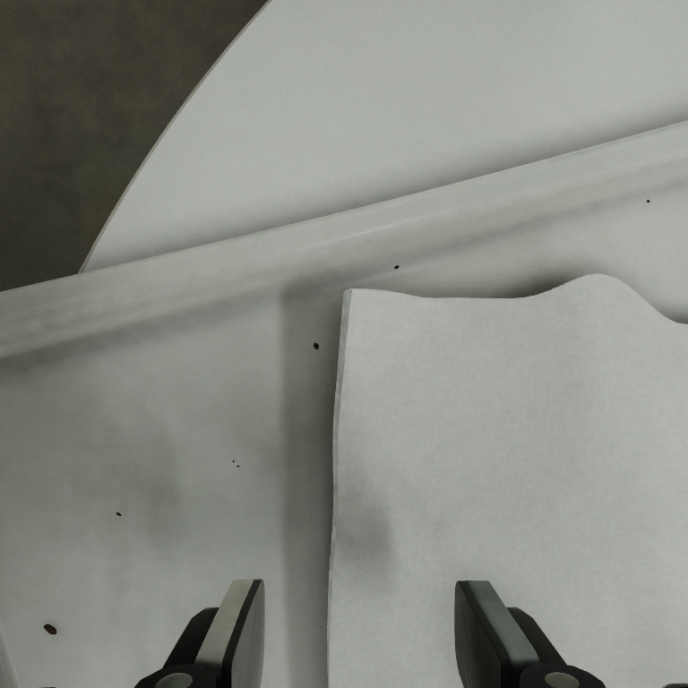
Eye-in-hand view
Question: Say how far the spot at column 173, row 189 is from the spot at column 320, row 538.
[A] 7.1 inches
[B] 4.9 inches
Answer: B

Question: Please estimate how far the spot at column 371, row 186 lies from the spot at column 660, row 546.
[A] 3.9 inches
[B] 5.8 inches
[C] 1.8 inches
[D] 2.6 inches
Answer: B

Question: The spot at column 320, row 538: how much farther than the spot at column 375, row 323?
[A] 0.6 inches
[B] 1.3 inches
[C] 0.3 inches
Answer: B

Question: Work out how far the spot at column 401, row 494 is from the camera's viewpoint.
[A] 3.5 inches
[B] 10.9 inches
[C] 2.0 inches
[D] 6.2 inches
Answer: D

Question: camera to the spot at column 336, row 327 distance pls
[A] 11.2 inches
[B] 16.9 inches
[C] 7.4 inches
Answer: C

Question: How far away from the viewer does the spot at column 173, row 189 sit?
[A] 7.1 inches
[B] 3.9 inches
Answer: A

